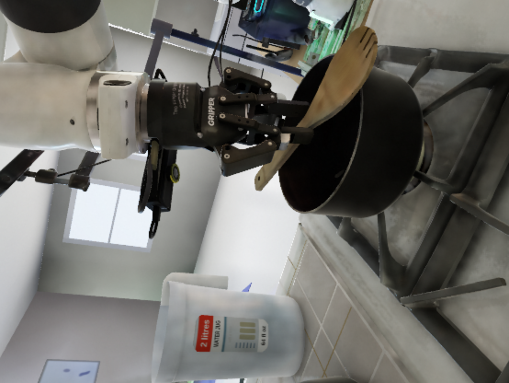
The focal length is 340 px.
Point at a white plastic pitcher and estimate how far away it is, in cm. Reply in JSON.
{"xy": [252, 348], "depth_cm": 47.4}
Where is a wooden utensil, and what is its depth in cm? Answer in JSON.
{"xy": [351, 73], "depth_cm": 32.6}
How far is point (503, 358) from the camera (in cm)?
27.7
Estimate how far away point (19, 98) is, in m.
0.313
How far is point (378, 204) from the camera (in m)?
0.356
